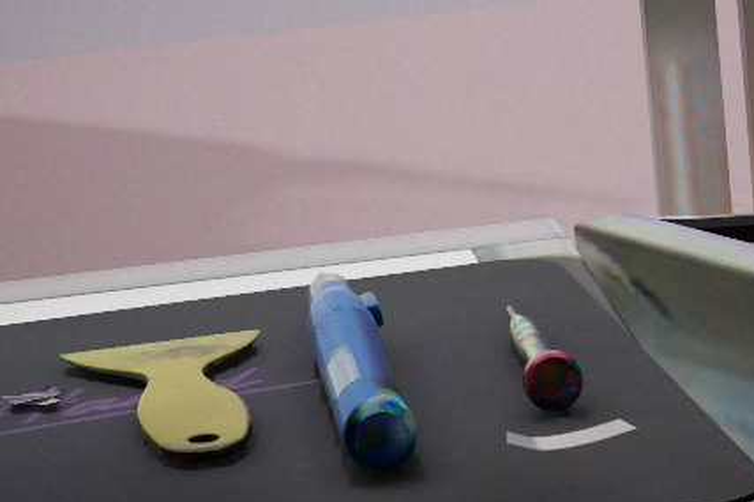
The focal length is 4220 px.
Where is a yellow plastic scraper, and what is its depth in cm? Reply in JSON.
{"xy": [179, 384], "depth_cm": 117.6}
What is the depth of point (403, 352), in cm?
120.6
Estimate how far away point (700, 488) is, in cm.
104.5
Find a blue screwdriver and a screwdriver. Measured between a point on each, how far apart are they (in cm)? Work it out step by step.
Blue screwdriver: pixel (357, 368), depth: about 111.1 cm
Screwdriver: pixel (544, 382), depth: about 112.3 cm
Offset in the image plane: about 4.9 cm
Depth offset = 112.3 - 111.1 = 1.2 cm
Total distance = sqrt(offset in the image plane^2 + depth offset^2) = sqrt(4.9^2 + 1.2^2) = 5.0 cm
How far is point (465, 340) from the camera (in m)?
1.21
